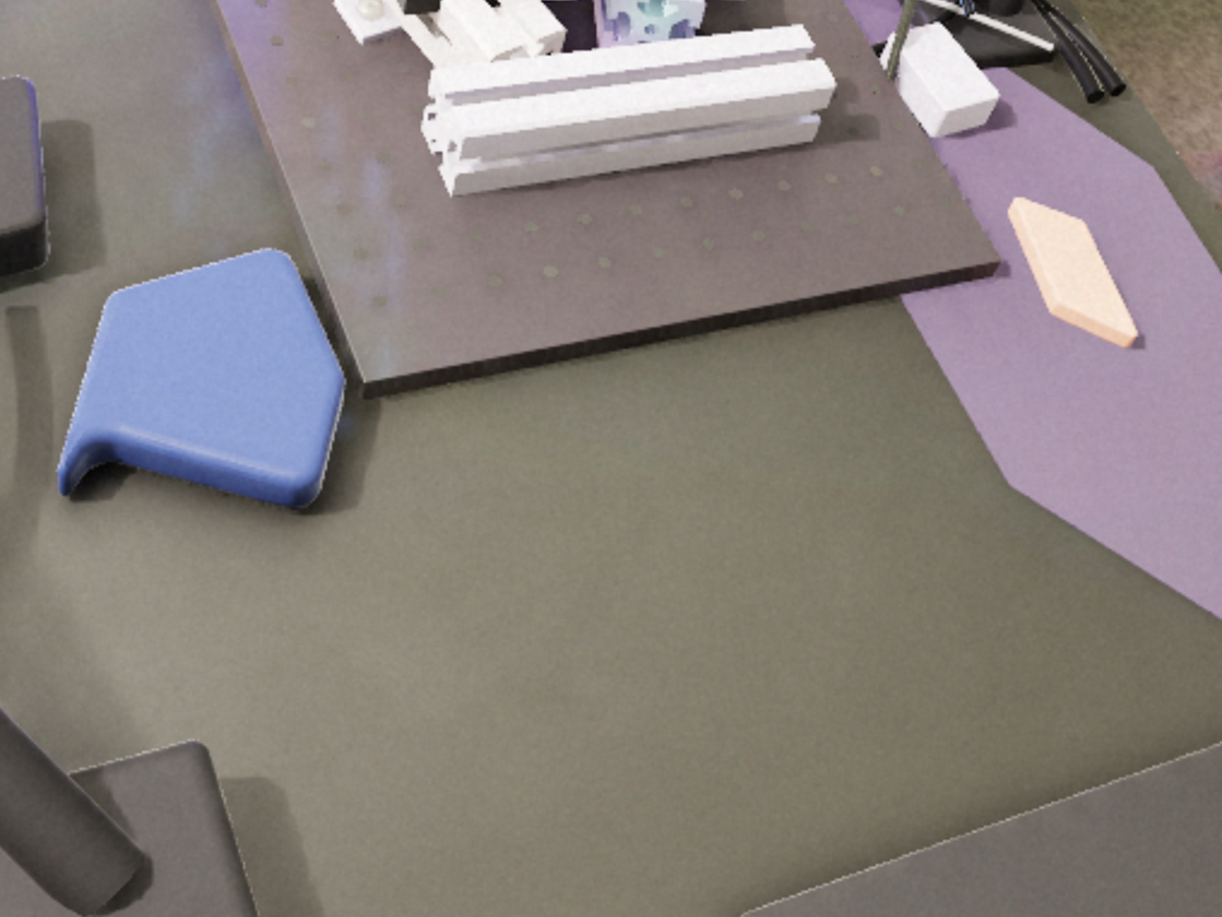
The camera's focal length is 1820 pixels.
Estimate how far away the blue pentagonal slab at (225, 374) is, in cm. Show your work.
Actual size: about 9.4 cm
Edge pixels: (87, 367), (345, 381)
Apparent size = sqrt((345 - 87)^2 + (381 - 367)^2) = 258 px
Distance from the camera = focal length * actual size / apparent size = 1820 * 9.4 / 258 = 66.3 cm
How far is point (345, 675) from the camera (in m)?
0.652
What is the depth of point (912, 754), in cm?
69.3
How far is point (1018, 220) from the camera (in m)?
0.870
